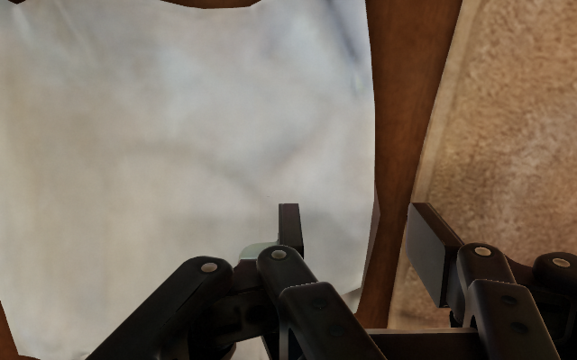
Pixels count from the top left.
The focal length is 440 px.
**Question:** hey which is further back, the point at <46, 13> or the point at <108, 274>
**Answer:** point at <108, 274>

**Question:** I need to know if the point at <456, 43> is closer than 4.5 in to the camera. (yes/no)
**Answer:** no

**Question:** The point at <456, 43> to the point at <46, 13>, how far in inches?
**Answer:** 5.9

